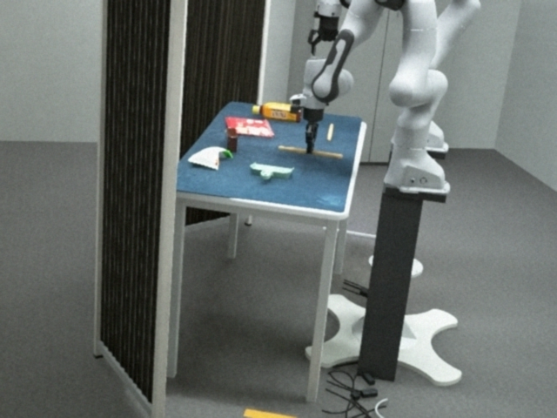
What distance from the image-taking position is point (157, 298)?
2.688 meters

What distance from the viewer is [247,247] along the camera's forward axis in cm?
425.5

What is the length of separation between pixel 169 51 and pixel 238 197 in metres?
0.610

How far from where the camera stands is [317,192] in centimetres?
293.4

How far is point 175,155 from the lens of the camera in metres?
2.458

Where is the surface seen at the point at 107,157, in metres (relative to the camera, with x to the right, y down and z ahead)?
(-0.562, -0.170, 2.919)

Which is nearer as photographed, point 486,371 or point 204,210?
point 486,371

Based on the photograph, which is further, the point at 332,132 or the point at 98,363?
the point at 332,132

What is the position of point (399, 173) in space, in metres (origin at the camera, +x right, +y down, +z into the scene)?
(0.404, -0.118, 2.972)

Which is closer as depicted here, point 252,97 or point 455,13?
point 455,13

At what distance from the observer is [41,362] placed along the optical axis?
3148 mm

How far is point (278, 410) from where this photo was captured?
3.005 metres

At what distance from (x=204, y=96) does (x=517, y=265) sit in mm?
1733

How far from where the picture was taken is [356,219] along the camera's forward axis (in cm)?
474.1

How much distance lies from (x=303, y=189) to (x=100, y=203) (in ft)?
2.247

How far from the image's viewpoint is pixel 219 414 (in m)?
2.955

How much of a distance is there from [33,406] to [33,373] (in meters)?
0.202
